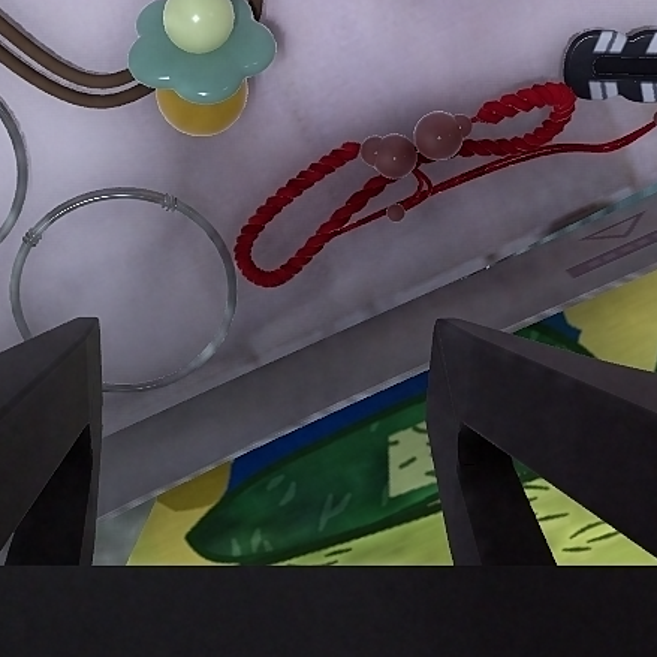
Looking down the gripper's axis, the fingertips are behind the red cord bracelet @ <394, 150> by 0.08 m.
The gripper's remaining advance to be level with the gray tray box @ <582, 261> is 0.06 m.
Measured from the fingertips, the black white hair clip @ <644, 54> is 0.11 m away.
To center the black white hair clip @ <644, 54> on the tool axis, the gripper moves 0.07 m right and 0.02 m up.
